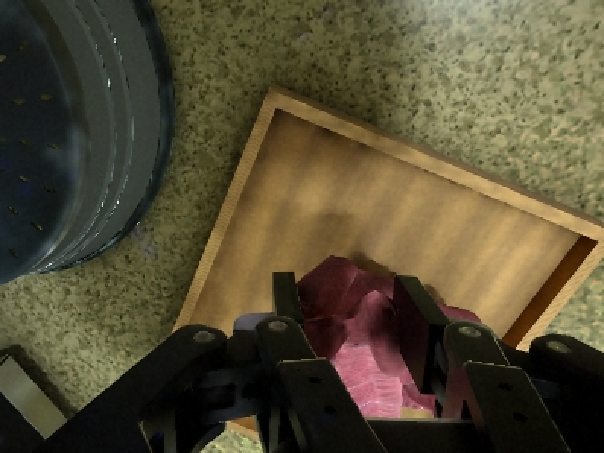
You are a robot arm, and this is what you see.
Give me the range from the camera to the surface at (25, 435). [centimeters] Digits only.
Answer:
34.4
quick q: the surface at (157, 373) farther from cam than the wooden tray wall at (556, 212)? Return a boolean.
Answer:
False
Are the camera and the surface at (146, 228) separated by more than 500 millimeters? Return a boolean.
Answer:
False
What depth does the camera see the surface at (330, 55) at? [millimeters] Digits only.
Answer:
296
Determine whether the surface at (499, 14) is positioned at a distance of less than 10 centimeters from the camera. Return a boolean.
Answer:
False
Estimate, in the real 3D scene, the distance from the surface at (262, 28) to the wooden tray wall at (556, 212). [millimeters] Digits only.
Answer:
201
